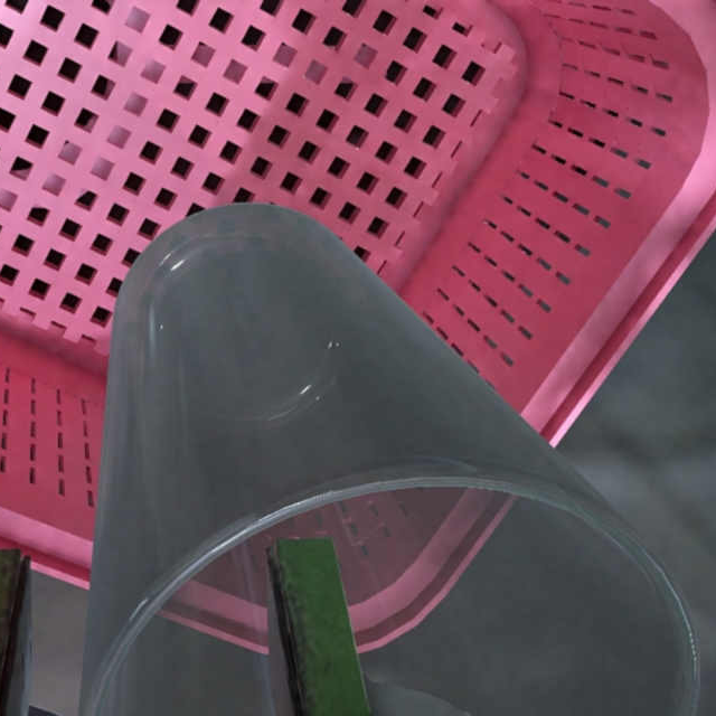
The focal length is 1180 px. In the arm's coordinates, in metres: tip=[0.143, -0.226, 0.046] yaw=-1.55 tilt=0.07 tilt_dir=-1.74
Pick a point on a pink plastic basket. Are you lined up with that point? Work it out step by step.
Pink plastic basket: pixel (707, 82)
Spot straight below the gripper: (131, 467)
Error right in the image ≈ 0.094 m
Error up in the image ≈ 0.056 m
Image right, in the arm's axes = (cos(yaw), sin(yaw)) = (cos(-1.55), sin(-1.55)) = (0.021, -1.000)
Image up, in the arm's axes = (-sin(yaw), cos(yaw)) = (1.000, 0.021)
Move = error right · image right + error up · image up = 0.094 · (0.021, -1.000) + 0.056 · (1.000, 0.021) = (0.058, -0.093) m
Goal = tip + move = (0.143, -0.226) + (0.058, -0.093) = (0.201, -0.319) m
Distance to move = √(0.058² + (-0.093)²) = 0.110 m
Lined up (within 0.02 m)? 0.110 ≥ 0.02, so no
